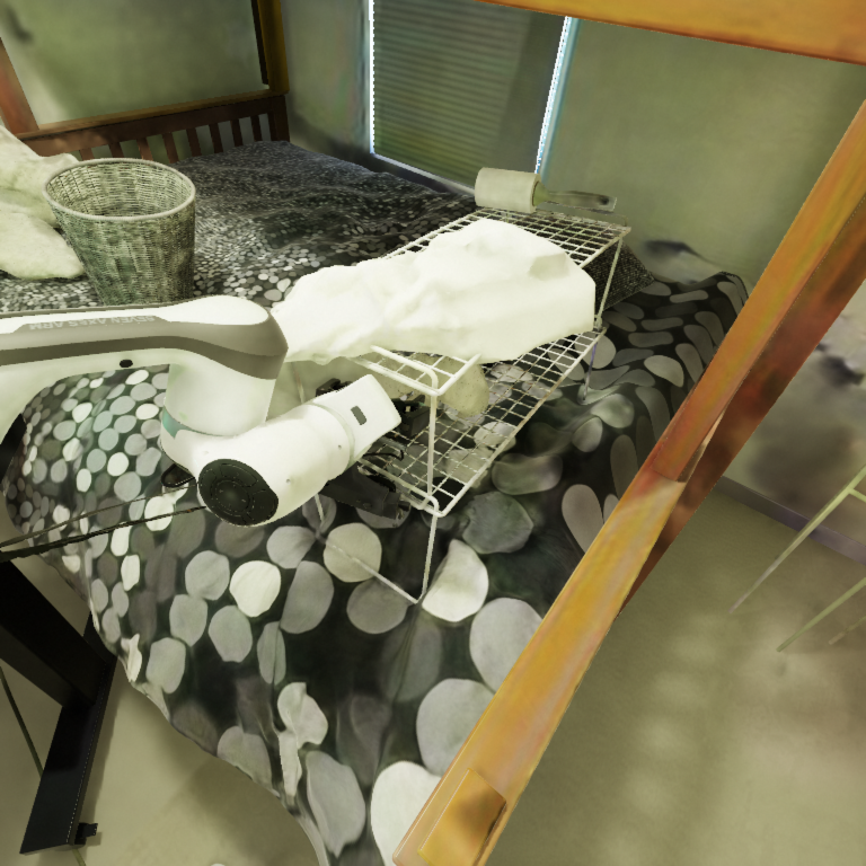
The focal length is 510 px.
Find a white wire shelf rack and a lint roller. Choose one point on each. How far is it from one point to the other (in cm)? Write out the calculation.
White wire shelf rack: pixel (450, 505), depth ≈ 62.8 cm
Lint roller: pixel (515, 191), depth ≈ 84.5 cm
Offset in the image plane ≈ 50.8 cm
Depth offset = 84.5 - 62.8 = 21.7 cm
Total distance = √(offset in the image plane² + depth offset²) = √(50.8² + 21.7²) = 55.2 cm
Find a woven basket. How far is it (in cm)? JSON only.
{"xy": [184, 241], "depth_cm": 108.4}
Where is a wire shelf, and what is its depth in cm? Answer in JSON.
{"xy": [563, 217], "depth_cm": 88.0}
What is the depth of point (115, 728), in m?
1.254
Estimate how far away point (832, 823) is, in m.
1.220
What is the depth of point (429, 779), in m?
0.589
